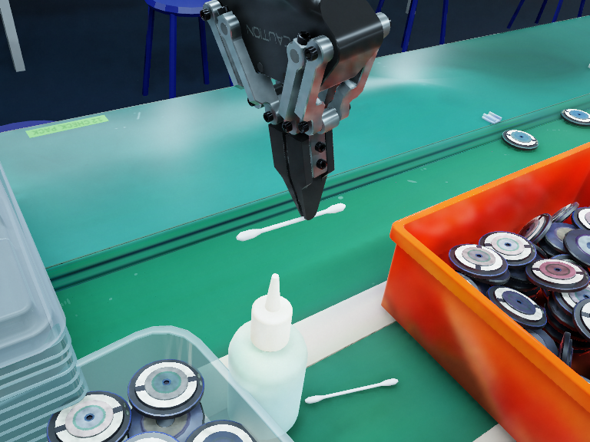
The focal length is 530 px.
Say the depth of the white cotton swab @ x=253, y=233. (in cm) 28.0 cm.
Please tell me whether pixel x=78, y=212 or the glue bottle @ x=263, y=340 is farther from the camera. Pixel x=78, y=212.
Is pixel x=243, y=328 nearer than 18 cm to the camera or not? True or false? False.
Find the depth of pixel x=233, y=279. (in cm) 49.7 cm.
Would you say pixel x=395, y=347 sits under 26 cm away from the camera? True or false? False.
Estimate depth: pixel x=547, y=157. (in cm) 72.6 cm.
